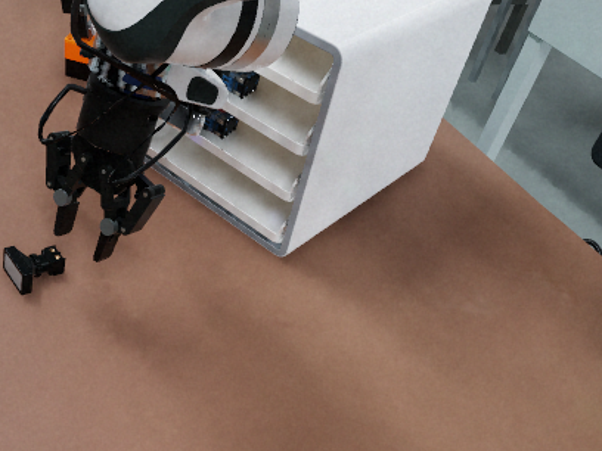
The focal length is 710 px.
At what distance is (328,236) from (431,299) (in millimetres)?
157

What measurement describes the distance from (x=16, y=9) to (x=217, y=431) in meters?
0.948

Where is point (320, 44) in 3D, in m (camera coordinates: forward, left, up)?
(0.739, -0.018, 0.183)

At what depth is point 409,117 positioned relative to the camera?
3.204 feet

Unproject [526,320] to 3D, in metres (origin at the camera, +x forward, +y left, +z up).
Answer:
(0.923, -0.276, -0.120)

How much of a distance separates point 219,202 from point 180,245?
8.4 cm

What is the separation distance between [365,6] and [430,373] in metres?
0.418

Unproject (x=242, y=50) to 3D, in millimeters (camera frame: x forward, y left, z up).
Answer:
(555, 46, 135)

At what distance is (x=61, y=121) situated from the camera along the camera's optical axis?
103.2 cm

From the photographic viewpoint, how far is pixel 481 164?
3.907 ft

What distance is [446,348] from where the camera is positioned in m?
0.853

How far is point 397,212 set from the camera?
103.9 centimetres

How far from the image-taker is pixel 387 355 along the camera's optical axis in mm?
822

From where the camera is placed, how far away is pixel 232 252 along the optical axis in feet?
2.938

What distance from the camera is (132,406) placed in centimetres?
68.7

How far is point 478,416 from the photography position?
0.785 metres
